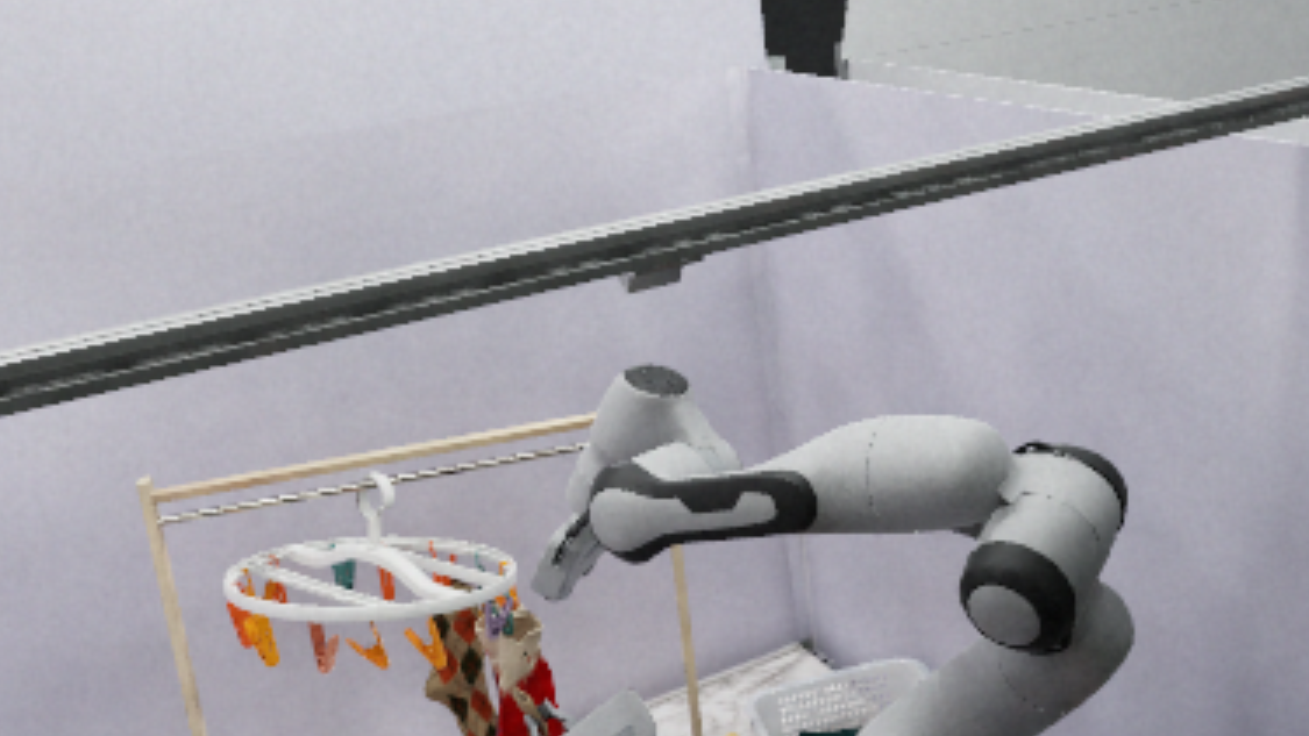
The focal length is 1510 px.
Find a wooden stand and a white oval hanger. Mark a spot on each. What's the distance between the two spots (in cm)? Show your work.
Wooden stand: at (155, 524), depth ≈ 172.2 cm
White oval hanger: at (249, 622), depth ≈ 169.8 cm
Difference in the image plane ≈ 15.8 cm
Depth difference = 172.2 − 169.8 = 2.4 cm
Total distance = √(difference in the image plane² + depth difference²) = √(15.8² + 2.4²) = 16.0 cm
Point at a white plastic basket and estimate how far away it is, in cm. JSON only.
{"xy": [762, 709], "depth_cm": 211.7}
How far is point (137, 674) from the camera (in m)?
1.91
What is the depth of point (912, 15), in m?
2.31
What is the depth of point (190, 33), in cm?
179.3
